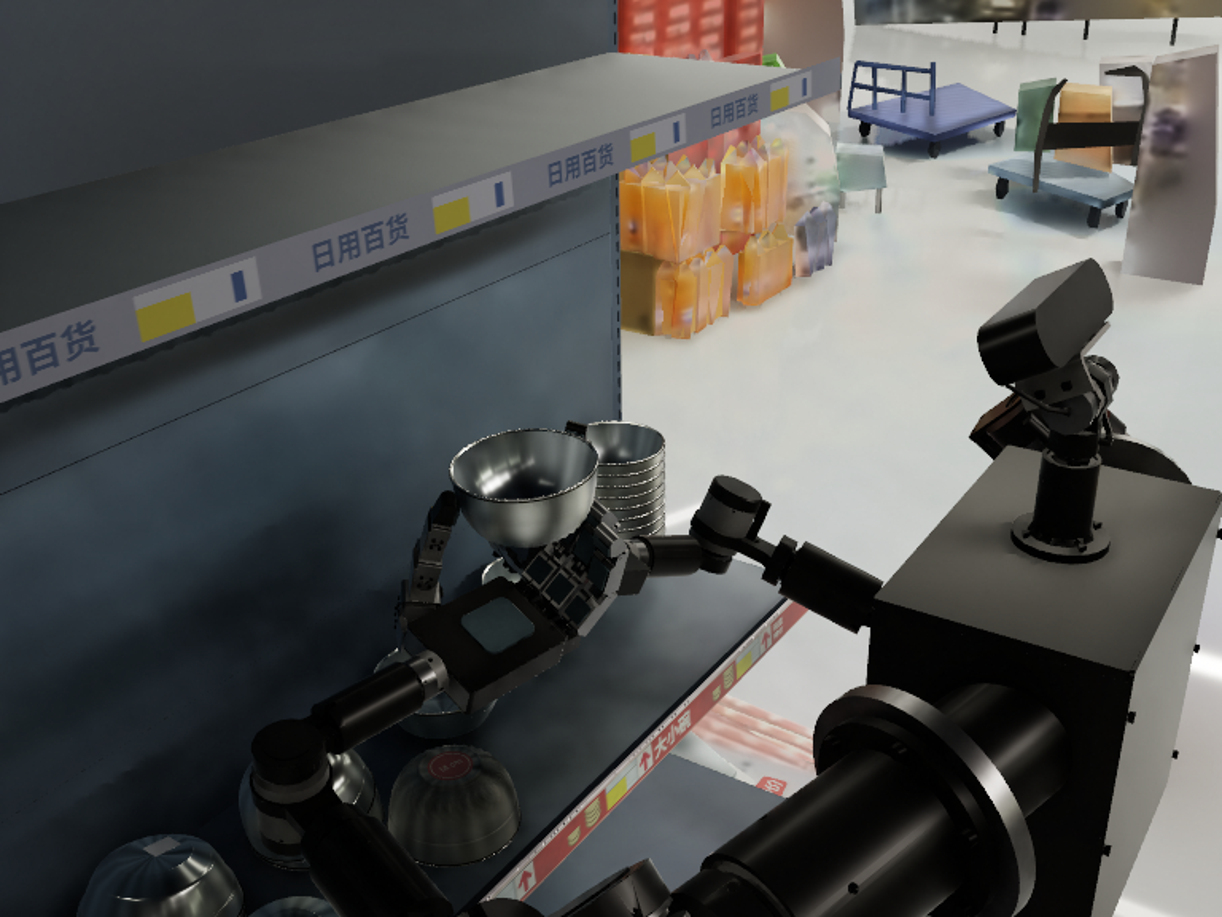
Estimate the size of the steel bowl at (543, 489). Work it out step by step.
Actual size ~ 13.0 cm
Edge pixels: (453, 487), (594, 487)
Size in the image = 594 - 453 = 141 px
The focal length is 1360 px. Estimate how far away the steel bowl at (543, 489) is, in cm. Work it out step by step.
Distance = focal length * actual size / size in the image = 1360 * 13.0 / 141 = 125.4 cm
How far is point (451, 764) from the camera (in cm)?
141.2
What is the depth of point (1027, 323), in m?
0.85
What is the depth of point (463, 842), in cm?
137.4
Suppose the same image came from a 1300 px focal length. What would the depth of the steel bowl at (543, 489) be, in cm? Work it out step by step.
Distance = focal length * actual size / size in the image = 1300 * 13.0 / 141 = 119.9 cm
